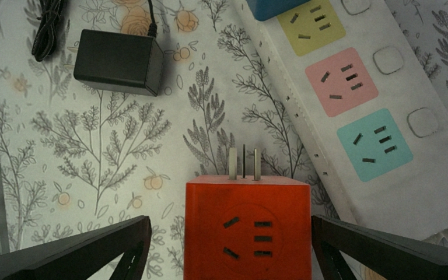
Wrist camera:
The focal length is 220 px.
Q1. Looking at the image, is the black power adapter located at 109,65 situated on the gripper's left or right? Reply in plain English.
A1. I'm going with left.

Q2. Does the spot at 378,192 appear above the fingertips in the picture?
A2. Yes.

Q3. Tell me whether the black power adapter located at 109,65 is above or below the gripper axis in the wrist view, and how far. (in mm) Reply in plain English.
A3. Offset is 89 millimetres up.

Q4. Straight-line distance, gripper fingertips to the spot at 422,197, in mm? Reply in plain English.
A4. It's 110 millimetres.

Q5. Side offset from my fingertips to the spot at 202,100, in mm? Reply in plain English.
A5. That's 20 millimetres left.

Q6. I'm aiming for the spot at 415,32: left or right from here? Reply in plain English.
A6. The answer is right.

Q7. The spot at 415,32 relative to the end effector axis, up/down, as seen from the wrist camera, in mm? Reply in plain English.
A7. The spot at 415,32 is 115 millimetres up.

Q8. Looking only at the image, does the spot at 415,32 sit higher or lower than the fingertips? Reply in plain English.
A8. In the image, the spot at 415,32 appears higher than the fingertips.

